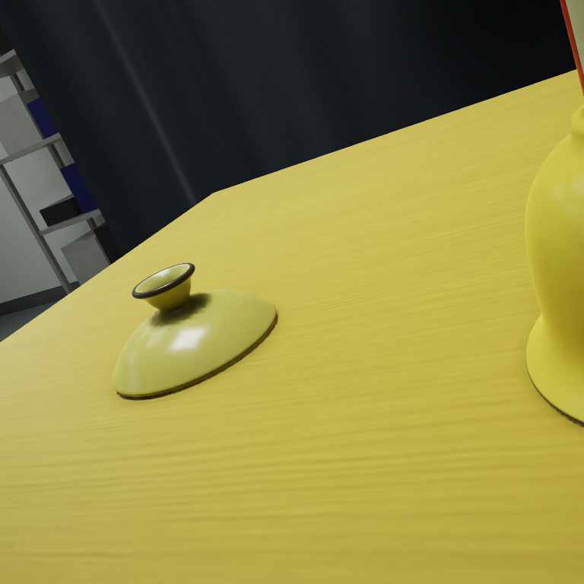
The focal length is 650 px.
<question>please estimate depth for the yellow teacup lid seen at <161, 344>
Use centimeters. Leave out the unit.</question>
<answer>25.4</answer>
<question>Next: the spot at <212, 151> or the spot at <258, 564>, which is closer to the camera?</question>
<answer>spot at <258, 564></answer>
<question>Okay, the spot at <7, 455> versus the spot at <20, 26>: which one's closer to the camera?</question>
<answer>spot at <7, 455></answer>
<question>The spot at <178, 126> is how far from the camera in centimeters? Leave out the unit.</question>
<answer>115.4</answer>
